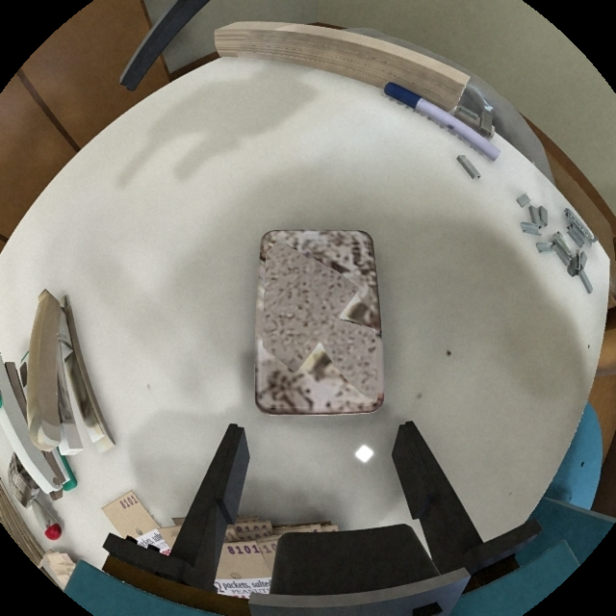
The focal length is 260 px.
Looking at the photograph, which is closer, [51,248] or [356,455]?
[356,455]

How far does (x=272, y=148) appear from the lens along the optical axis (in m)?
0.175

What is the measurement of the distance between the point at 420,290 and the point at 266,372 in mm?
101

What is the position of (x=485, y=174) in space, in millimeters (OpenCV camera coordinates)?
(163, -122, 176)

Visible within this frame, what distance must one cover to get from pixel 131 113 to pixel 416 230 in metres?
0.357

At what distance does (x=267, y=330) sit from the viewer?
4.79 inches

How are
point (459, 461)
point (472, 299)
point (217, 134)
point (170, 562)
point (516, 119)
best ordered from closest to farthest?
point (170, 562) < point (459, 461) < point (472, 299) < point (217, 134) < point (516, 119)

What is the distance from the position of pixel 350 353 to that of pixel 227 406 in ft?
0.235

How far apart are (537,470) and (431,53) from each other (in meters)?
0.597

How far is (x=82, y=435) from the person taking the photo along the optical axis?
118 mm

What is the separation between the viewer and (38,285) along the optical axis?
0.480 feet

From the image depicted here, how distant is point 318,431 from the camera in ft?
0.412

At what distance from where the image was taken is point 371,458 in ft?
0.398

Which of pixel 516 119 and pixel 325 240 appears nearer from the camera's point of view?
pixel 325 240

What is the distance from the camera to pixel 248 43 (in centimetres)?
20.1

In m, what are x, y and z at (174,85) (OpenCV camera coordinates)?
(-0.176, -0.295, 0.218)

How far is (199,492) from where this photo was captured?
6.9 cm
